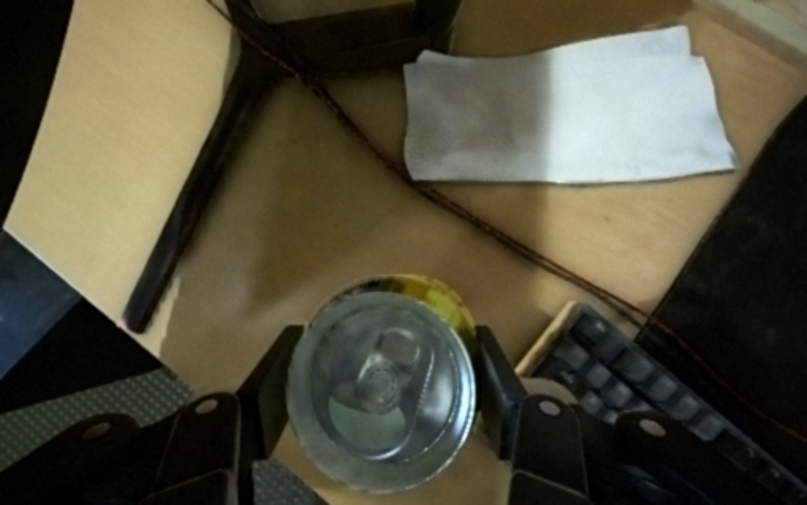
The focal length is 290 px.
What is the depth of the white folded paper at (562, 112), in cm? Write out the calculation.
Real size ~ 29.5 cm
Edges: (406, 128), (715, 98)
Apparent size = sqrt((715 - 406)**2 + (128 - 98)**2) = 310 px
Depth = focal length * real size / apparent size = 290 * 29.5 / 310 = 27.6 cm
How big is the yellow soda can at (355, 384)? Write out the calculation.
Real size ~ 5.8 cm
Edges: (286, 384), (481, 384)
Apparent size = 481 - 286 = 195 px
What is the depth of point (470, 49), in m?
0.291
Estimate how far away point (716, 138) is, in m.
0.268
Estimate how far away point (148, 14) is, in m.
0.298
